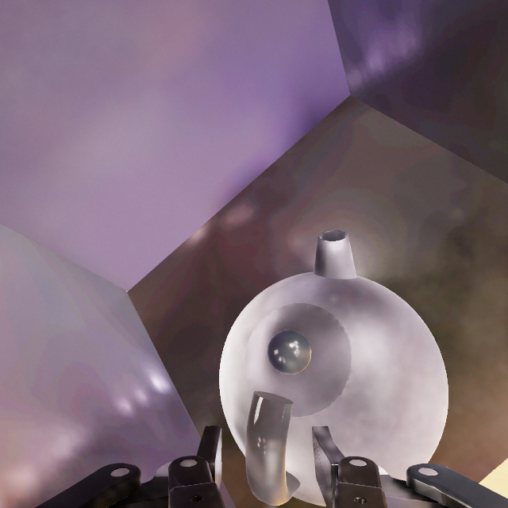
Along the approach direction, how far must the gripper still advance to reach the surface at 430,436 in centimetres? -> 1.9
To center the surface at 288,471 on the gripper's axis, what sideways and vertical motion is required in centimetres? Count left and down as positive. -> (-1.0, +1.6)
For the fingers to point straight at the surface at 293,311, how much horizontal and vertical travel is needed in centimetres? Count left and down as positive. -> (-1.3, -5.6)
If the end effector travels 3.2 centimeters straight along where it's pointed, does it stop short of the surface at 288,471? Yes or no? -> no
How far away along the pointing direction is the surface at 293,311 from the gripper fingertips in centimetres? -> 2.0
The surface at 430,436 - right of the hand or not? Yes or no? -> yes
